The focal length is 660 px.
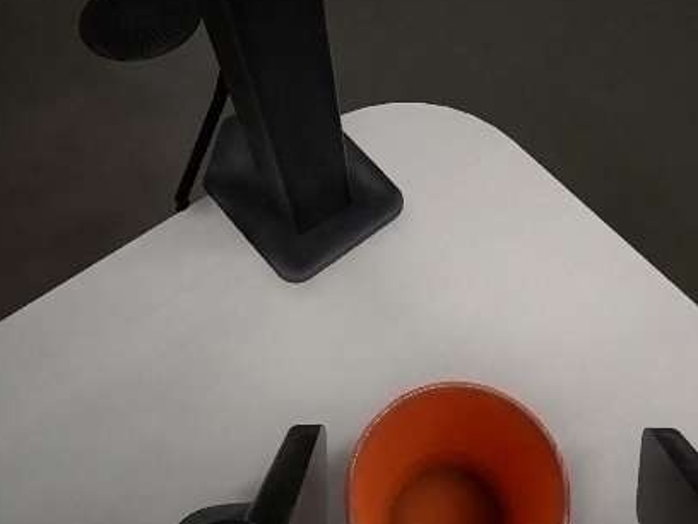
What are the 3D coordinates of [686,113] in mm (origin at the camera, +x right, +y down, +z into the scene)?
(554, -244, 1029)

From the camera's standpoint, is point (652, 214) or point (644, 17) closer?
point (652, 214)

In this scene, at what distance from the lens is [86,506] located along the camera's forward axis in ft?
0.581

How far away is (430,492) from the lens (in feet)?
0.544

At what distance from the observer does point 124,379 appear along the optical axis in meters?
0.193

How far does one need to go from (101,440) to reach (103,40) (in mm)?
1164

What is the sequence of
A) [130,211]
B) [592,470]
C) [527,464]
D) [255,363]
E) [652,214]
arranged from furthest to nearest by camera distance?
[130,211] → [652,214] → [255,363] → [592,470] → [527,464]

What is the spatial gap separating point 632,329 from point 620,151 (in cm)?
91.2

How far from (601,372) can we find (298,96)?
0.363ft

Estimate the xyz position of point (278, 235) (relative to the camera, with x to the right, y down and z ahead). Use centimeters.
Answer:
(-2.1, -0.8, 20.6)

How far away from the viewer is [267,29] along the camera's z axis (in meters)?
0.136

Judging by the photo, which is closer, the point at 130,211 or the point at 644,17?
the point at 130,211

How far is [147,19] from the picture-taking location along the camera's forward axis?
48.18 inches

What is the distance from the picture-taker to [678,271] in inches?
35.30

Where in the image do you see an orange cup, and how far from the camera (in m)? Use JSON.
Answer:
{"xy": [498, 500], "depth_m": 0.163}

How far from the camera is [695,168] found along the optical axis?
977 millimetres

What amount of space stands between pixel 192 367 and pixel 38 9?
1276 mm

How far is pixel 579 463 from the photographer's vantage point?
16.8 centimetres
